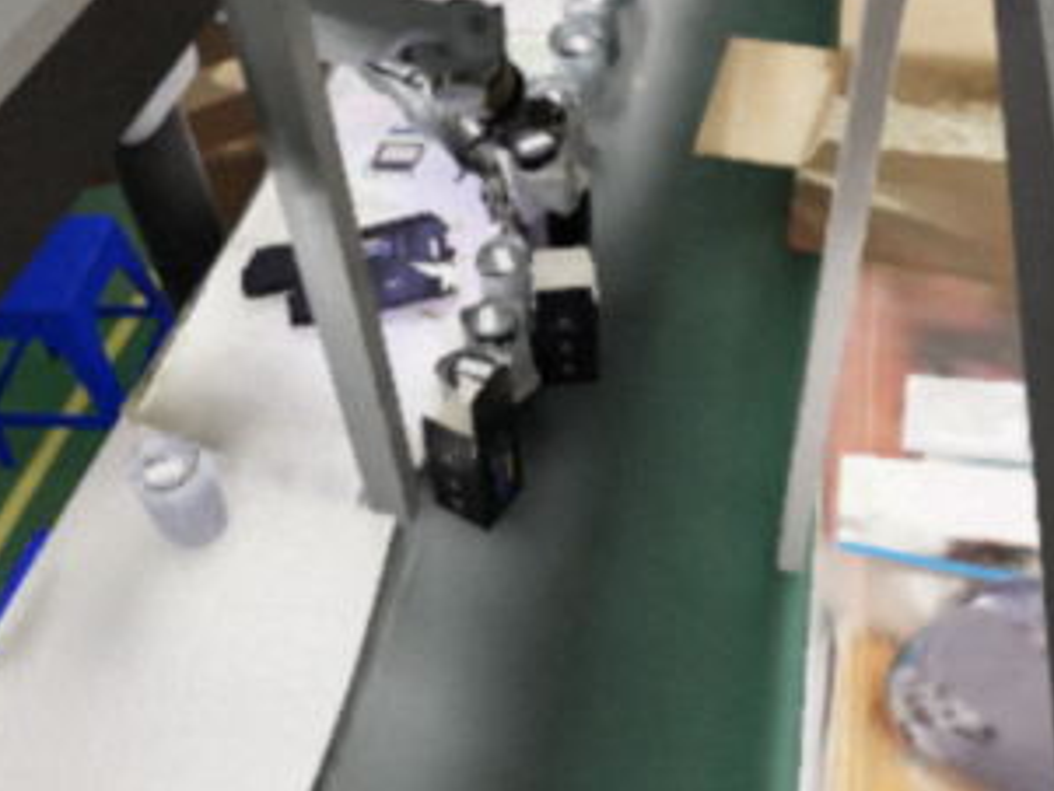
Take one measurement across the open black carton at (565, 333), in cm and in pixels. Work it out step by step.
Real span ≈ 17.7 cm
Edges: (565, 248), (565, 385)
Span in pixels = 385 - 248 = 137 px
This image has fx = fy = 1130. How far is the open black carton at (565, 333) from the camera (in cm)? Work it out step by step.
Distance = focal length × real span / span in pixels = 1130 × 17.7 / 137 = 146.0 cm
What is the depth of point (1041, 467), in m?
0.532
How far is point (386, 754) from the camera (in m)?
1.156
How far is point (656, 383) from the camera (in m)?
1.447
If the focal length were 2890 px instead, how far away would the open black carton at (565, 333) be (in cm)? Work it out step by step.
Distance = focal length × real span / span in pixels = 2890 × 17.7 / 137 = 373.4 cm
